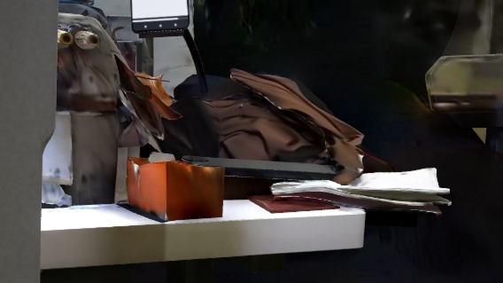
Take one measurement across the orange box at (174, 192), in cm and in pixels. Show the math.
True size ≈ 5.9 cm
Endpoints: (173, 220), (176, 160)
Size in pixels = √((176 - 173)² + (220 - 160)²) = 60 px
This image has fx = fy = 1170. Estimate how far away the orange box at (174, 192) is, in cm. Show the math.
Depth = focal length × true size / size in pixels = 1170 × 5.9 / 60 = 115.0 cm
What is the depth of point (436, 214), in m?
1.240
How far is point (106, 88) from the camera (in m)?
1.235
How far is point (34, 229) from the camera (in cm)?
86.7
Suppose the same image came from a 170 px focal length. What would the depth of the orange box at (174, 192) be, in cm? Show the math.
Depth = focal length × true size / size in pixels = 170 × 5.9 / 60 = 16.7 cm
